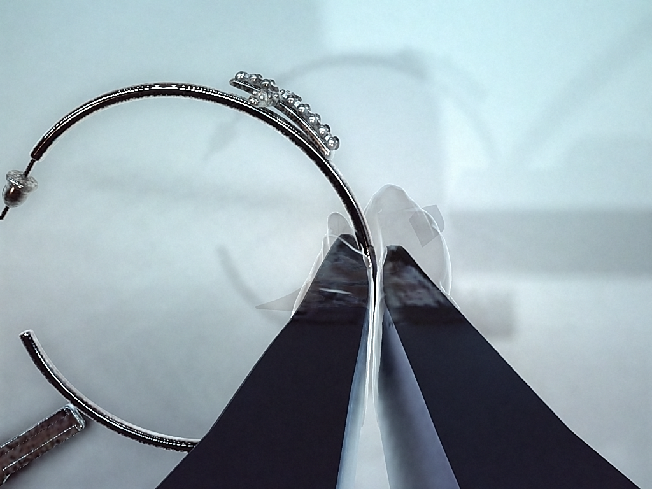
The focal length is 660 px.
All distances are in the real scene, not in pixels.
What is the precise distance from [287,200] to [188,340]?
3.5 cm

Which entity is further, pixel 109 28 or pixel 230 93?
pixel 109 28

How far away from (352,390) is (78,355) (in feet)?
0.297

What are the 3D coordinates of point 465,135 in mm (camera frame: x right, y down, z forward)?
(27, -21, 127)

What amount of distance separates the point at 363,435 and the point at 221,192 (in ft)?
0.188

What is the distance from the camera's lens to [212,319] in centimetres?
13.2

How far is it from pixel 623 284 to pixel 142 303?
0.096 m

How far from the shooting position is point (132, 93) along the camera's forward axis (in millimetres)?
86

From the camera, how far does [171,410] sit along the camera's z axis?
135 mm

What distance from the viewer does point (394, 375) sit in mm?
71

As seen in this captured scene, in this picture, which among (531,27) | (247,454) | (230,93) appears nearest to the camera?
(247,454)

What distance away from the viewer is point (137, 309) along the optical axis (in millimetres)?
132

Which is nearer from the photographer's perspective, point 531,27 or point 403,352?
point 403,352

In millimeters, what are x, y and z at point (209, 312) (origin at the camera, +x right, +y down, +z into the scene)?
(-24, 14, 132)

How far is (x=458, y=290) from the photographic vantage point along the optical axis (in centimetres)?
13.1

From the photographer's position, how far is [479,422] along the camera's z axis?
56 mm

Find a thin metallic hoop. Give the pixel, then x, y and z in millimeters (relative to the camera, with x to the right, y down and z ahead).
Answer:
(262, 97), at (-8, -18, 80)

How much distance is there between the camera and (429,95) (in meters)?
0.126
